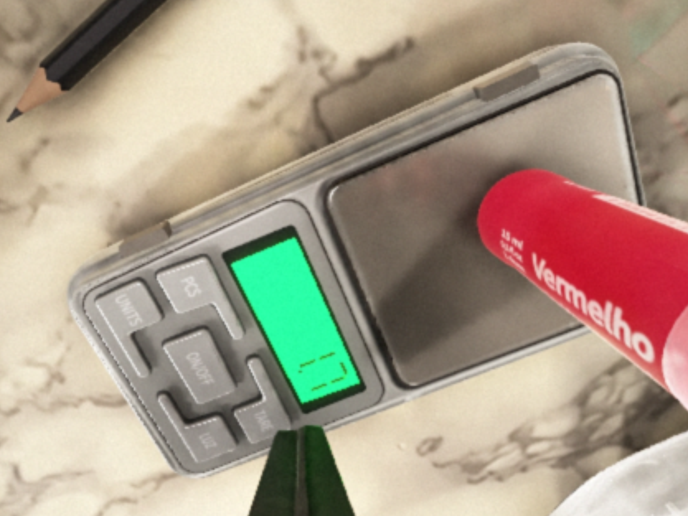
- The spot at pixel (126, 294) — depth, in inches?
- Estimated at 3.5 inches.
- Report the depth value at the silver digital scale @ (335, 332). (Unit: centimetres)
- About 10.1 centimetres from the camera.
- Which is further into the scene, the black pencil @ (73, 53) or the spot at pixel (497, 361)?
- That would be the spot at pixel (497, 361).
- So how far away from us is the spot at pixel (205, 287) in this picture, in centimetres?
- Somewhere near 9.1 centimetres.
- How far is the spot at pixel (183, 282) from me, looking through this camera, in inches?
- Close to 3.5 inches.
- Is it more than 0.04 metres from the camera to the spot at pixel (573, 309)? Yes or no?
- yes
